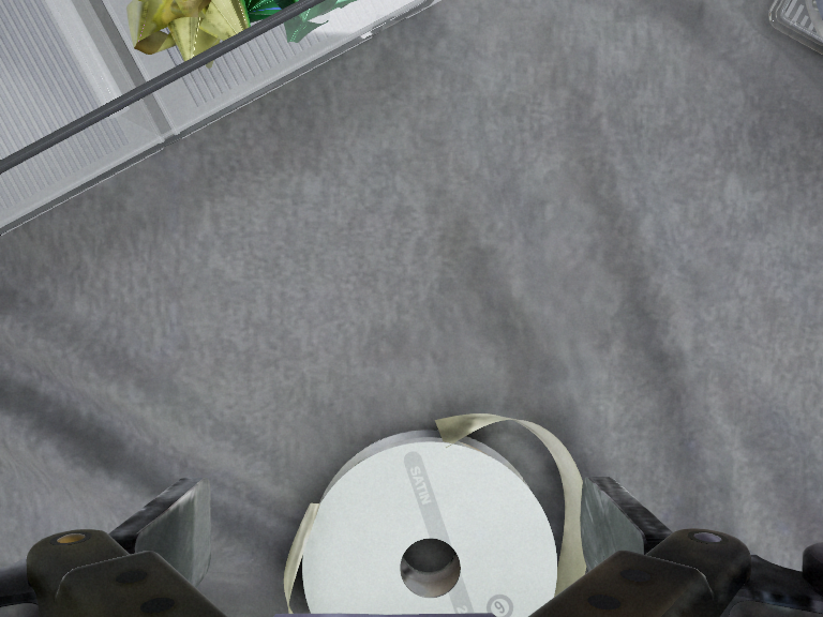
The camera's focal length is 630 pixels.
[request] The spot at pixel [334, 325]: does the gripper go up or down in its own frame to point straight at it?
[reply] up
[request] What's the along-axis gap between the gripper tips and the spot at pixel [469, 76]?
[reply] 6.5 cm
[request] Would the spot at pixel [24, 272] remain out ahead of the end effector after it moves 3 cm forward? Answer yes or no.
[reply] yes
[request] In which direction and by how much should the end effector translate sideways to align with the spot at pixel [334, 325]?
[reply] left 2.4 cm
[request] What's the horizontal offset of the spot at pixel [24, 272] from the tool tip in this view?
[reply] left 13.4 cm
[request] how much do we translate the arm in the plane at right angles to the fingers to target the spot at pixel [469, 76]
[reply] right 2.4 cm, up 13.0 cm
